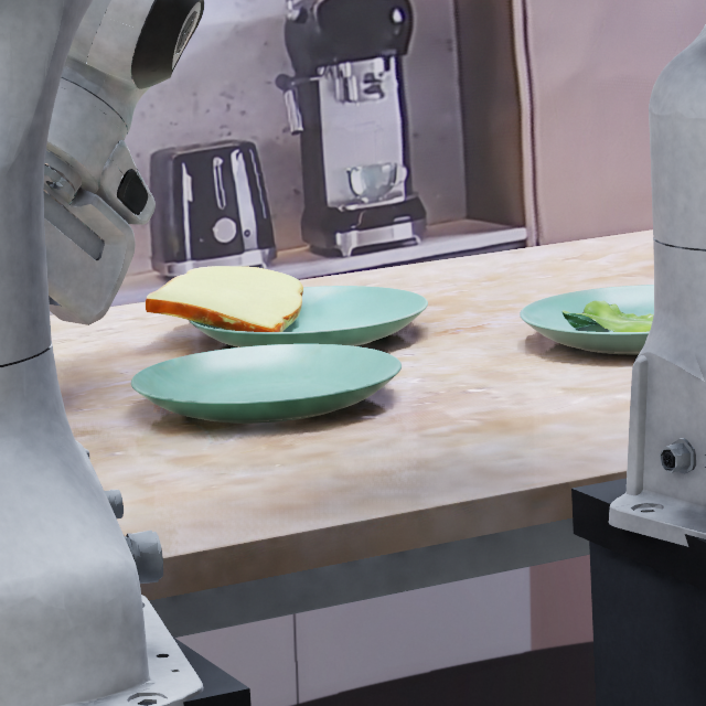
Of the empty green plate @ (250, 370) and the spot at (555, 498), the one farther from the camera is the empty green plate @ (250, 370).
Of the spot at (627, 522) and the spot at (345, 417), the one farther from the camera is the spot at (345, 417).
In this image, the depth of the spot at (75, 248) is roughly 1.9 m.
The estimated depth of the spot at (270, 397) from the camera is 1.8 m.
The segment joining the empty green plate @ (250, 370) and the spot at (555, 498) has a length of 0.4 m.
